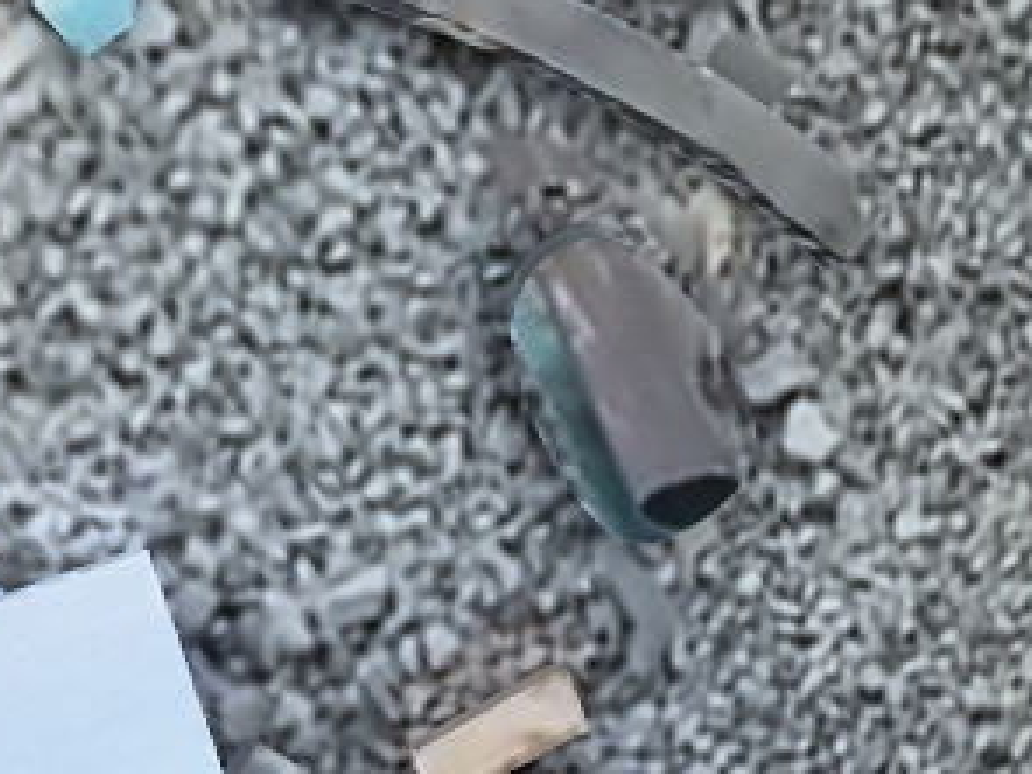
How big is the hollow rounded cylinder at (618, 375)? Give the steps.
Physical size ≈ 10.2 cm
Edges: (534, 249), (711, 514)
Apparent size = √((711 − 534)² + (514 − 249)²) = 319 px
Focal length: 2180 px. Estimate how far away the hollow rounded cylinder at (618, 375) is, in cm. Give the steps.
Depth = focal length × physical size ÷ apparent size = 2180 × 10.2 ÷ 319 = 69.7 cm
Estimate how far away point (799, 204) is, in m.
0.71
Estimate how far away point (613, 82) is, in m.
0.70
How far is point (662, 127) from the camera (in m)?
0.71
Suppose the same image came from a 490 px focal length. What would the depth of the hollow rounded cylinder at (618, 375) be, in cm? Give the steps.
Depth = focal length × physical size ÷ apparent size = 490 × 10.2 ÷ 319 = 15.7 cm
